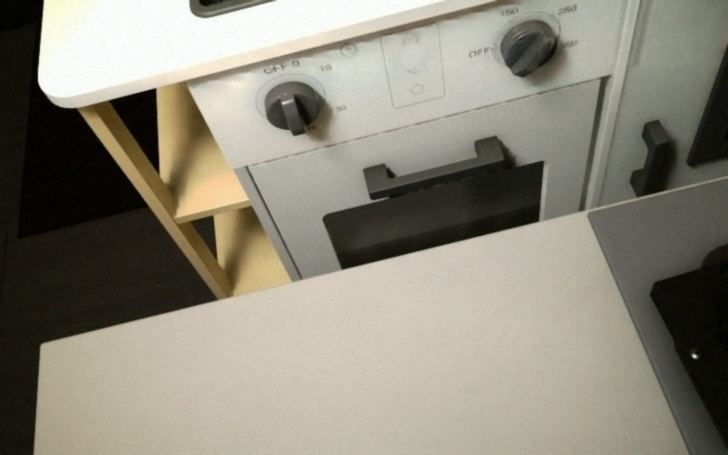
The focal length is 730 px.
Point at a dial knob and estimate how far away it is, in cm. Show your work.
Location: (536, 43)
Edges: (504, 62), (552, 29)
Size in pixels = √((552 - 504)² + (62 - 29)²) = 58 px
Actual size ≈ 4.0 cm
Distance = focal length × actual size / size in pixels = 730 × 4.0 / 58 = 50.3 cm
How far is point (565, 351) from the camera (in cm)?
47.4
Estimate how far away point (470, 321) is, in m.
0.495
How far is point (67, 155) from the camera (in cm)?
122.2
